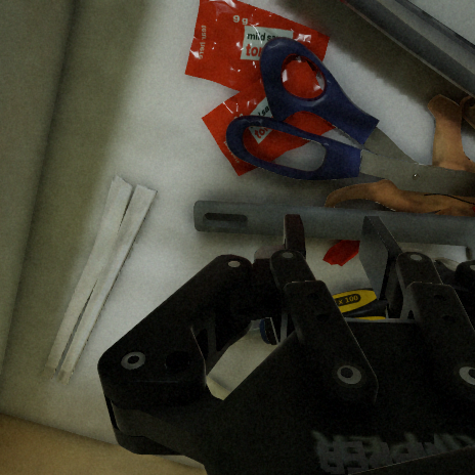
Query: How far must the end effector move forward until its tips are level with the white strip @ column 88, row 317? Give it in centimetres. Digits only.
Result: 6.7
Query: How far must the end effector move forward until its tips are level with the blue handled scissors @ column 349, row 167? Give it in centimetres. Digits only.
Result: 5.1
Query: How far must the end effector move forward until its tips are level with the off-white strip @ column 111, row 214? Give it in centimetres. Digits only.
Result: 6.4
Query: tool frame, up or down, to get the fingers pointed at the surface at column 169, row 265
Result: down
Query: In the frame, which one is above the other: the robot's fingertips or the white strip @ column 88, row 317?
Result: the robot's fingertips
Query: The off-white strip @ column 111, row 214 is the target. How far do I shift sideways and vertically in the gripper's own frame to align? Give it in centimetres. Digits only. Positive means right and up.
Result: -13.1, -1.7
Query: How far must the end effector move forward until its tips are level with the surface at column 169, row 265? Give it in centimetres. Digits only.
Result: 6.9
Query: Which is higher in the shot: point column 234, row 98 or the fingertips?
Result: point column 234, row 98
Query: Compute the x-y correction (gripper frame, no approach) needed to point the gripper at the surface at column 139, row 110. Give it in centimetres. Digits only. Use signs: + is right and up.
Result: -10.2, 4.7
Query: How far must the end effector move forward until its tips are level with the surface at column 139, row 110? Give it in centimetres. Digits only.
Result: 6.6
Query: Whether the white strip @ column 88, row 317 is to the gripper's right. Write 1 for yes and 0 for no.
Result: 0
